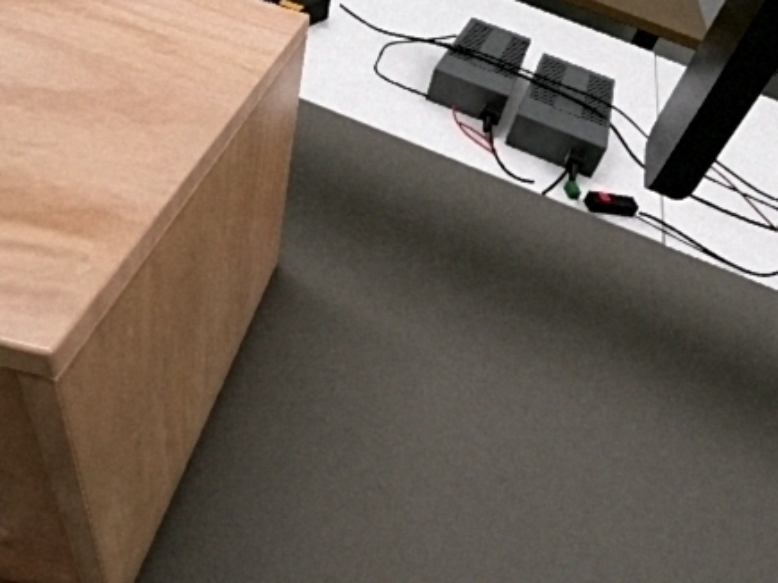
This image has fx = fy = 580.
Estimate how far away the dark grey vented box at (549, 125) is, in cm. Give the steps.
Physical span: about 11.7 cm
Opposite edges: (517, 111), (605, 149)
Span in the image = sqrt((605 - 517)^2 + (149 - 111)^2) = 96 px
Distance = focal length * physical span / span in the image = 580 * 11.7 / 96 = 70.7 cm
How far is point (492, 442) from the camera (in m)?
0.403
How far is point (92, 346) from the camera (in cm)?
16.7
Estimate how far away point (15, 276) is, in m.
0.159
